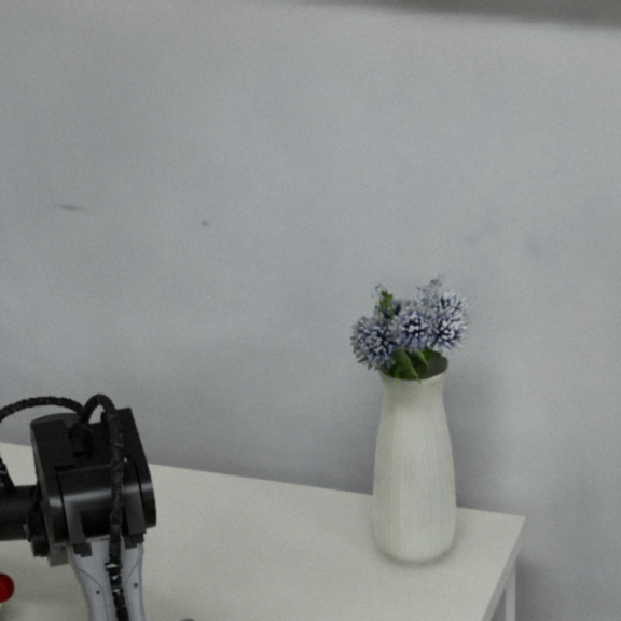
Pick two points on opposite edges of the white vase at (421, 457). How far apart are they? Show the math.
Physical size ≈ 8.7 cm
Edge pixels: (375, 457), (452, 457)
Size in pixels = 452 − 375 = 77 px
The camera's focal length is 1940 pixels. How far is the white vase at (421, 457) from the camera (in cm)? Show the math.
Depth = focal length × physical size / size in pixels = 1940 × 8.7 / 77 = 219.2 cm
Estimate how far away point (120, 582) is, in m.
1.684
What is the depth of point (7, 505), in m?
2.005
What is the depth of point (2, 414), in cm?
195.5
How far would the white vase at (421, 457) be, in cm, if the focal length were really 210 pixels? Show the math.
Depth = focal length × physical size / size in pixels = 210 × 8.7 / 77 = 23.7 cm
